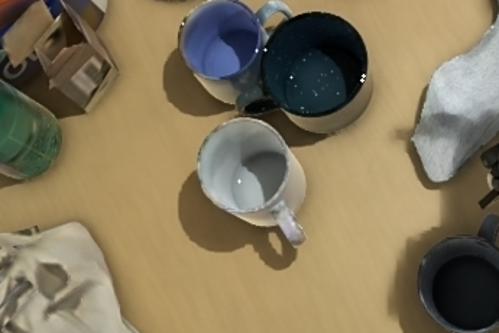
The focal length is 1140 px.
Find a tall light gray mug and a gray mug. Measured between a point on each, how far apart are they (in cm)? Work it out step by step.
Tall light gray mug: pixel (249, 171), depth ≈ 118.6 cm
Gray mug: pixel (453, 270), depth ≈ 111.7 cm
Gap in the image plane ≈ 21.9 cm
Depth gap = 118.6 - 111.7 = 6.9 cm
Total distance = √(gap in the image plane² + depth gap²) = √(21.9² + 6.9²) = 23.0 cm
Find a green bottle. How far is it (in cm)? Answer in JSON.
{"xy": [3, 125], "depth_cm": 110.7}
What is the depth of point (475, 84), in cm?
112.7
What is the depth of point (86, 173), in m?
1.231
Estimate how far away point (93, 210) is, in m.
1.219
